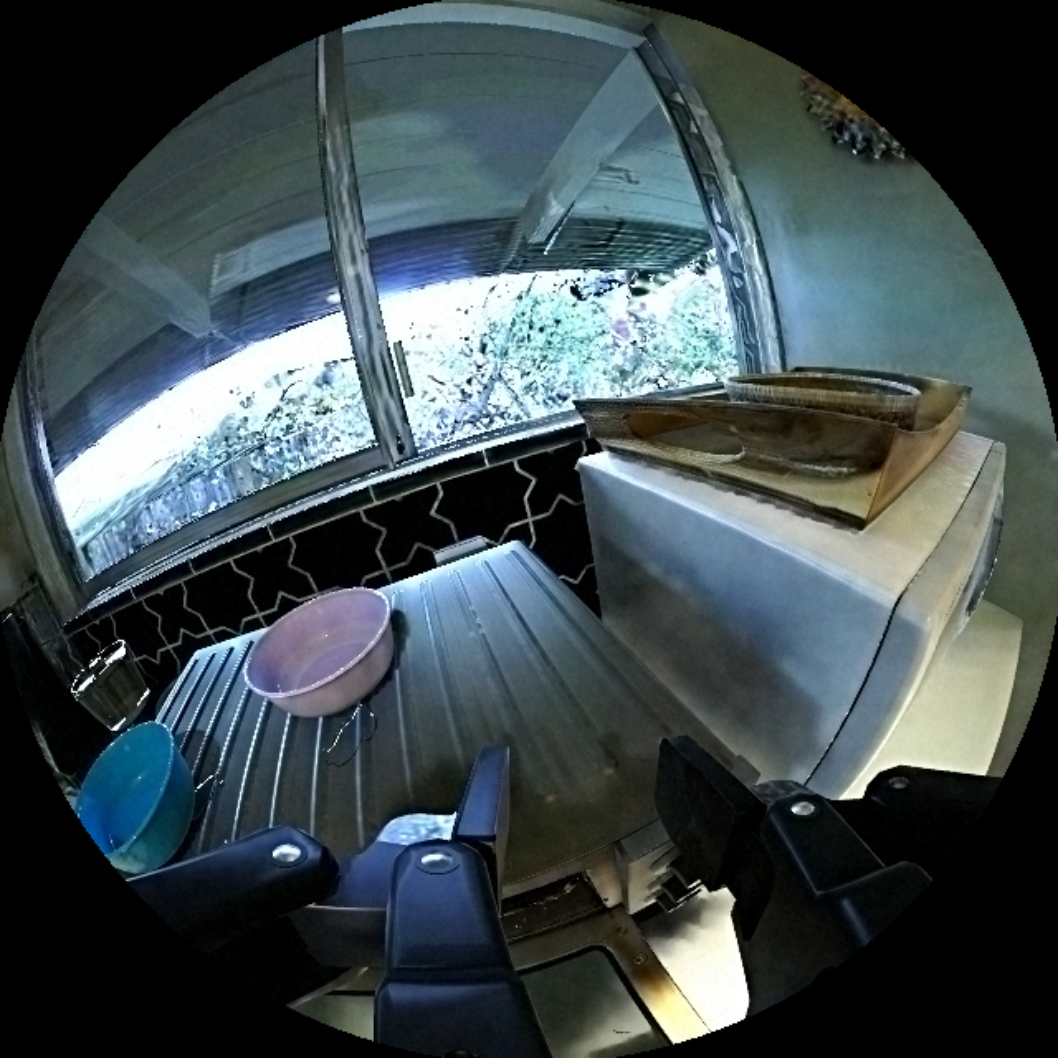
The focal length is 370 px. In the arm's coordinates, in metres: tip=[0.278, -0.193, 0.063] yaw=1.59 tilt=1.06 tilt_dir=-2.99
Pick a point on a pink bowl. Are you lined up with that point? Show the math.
Pink bowl: at (305, 680)
Where the gripper would land if lowered straight down: (606, 845)
Offset right in the image ≈ -0.196 m
Offset up in the image ≈ 0.110 m
Image right, in the arm's axes = (cos(yaw), sin(yaw)) = (cos(1.59), sin(1.59)) = (-0.019, 1.000)
Image up, in the arm's axes = (-sin(yaw), cos(yaw)) = (-1.000, -0.019)
Move = offset right * image right + offset up * image up = -0.196 * (-0.019, 1.000) + 0.110 * (-1.000, -0.019) = (-0.106, -0.198) m
New position = tip + move = (0.278, -0.193) + (-0.106, -0.198) = (0.172, -0.391) m
Distance to move = sqrt((-0.106)^2 + (-0.198)^2) = 0.225 m
Lined up (within 0.02 m)? 0.225 >= 0.02, so no
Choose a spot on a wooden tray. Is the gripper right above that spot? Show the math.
Wooden tray: at (814, 476)
Where the gripper would land if lowered straight down: (606, 845)
Offset right in the image ≈ 0.155 m
Offset up in the image ≈ 0.119 m
Image right, in the arm's axes = (cos(yaw), sin(yaw)) = (cos(1.59), sin(1.59)) = (-0.019, 1.000)
Image up, in the arm's axes = (-sin(yaw), cos(yaw)) = (-1.000, -0.019)
Move = offset right * image right + offset up * image up = 0.155 * (-0.019, 1.000) + 0.119 * (-1.000, -0.019) = (-0.122, 0.153) m
New position = tip + move = (0.278, -0.193) + (-0.122, 0.153) = (0.156, -0.040) m
Distance to move = sqrt((-0.122)^2 + 0.153^2) = 0.196 m
Lined up (within 0.02 m)? 0.196 >= 0.02, so no
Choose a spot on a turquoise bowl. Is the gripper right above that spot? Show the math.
Turquoise bowl: at (162, 729)
Where the gripper would land if lowered straight down: (606, 845)
Offset right in the image ≈ -0.262 m
Offset up in the image ≈ 0.017 m
Image right, in the arm's axes = (cos(yaw), sin(yaw)) = (cos(1.59), sin(1.59)) = (-0.019, 1.000)
Image up, in the arm's axes = (-sin(yaw), cos(yaw)) = (-1.000, -0.019)
Move = offset right * image right + offset up * image up = -0.262 * (-0.019, 1.000) + 0.017 * (-1.000, -0.019) = (-0.012, -0.262) m
New position = tip + move = (0.278, -0.193) + (-0.012, -0.262) = (0.266, -0.455) m
Distance to move = sqrt((-0.012)^2 + (-0.262)^2) = 0.262 m
Lined up (within 0.02 m)? 0.262 >= 0.02, so no
